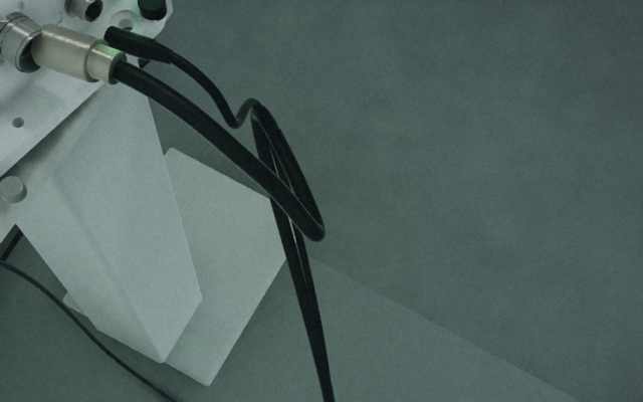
what depth is the spot at pixel (x=79, y=298) at
Measure in millimeters. Use a full sentence. The picture puts the spot at pixel (x=79, y=298) at a depth of 865 millimetres.
how far the spot at pixel (x=508, y=87) from the spot at pixel (x=552, y=399)
Measure in millimeters. Use a full sentence. The vector from the spot at pixel (x=508, y=87) to the spot at pixel (x=552, y=399) has a length of 457 millimetres.
checking depth order, the spot at pixel (x=508, y=87) or the spot at pixel (x=552, y=399) nearer the camera? Use a full sentence. From the camera's viewpoint, the closer of the spot at pixel (x=508, y=87) and the spot at pixel (x=552, y=399) is the spot at pixel (x=552, y=399).
Could you estimate how far the spot at pixel (x=608, y=257) is from the camera (millimeters)? Use a full sentence. From the lens, the spot at pixel (x=608, y=257) is about 1094 millimetres away.
Next, the distance between the spot at pixel (x=18, y=237) and the spot at pixel (x=472, y=382). Measure in millimeters. Use a full sentence. The 3D distance between the spot at pixel (x=18, y=237) and the spot at pixel (x=472, y=382) comes to 625 millimetres.
Distance of the spot at pixel (x=474, y=342) from the lens (millimeters)? Use a full sentence. The spot at pixel (x=474, y=342) is at a depth of 1042 millimetres.
What depth does the camera see the spot at pixel (x=18, y=237) at (millimeters)? Use a full sentence. In camera coordinates, the spot at pixel (x=18, y=237) has a depth of 1062 millimetres.
